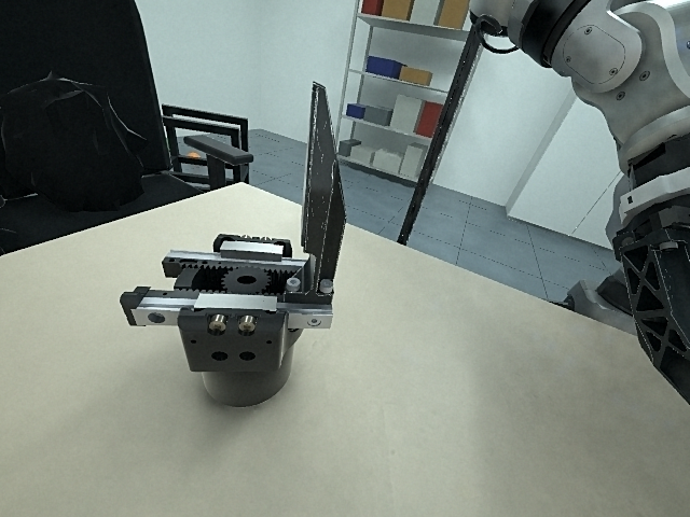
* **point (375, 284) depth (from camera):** 0.243 metres
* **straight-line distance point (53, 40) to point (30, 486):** 1.130 metres
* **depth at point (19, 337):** 0.148 metres
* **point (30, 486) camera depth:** 0.103 metres
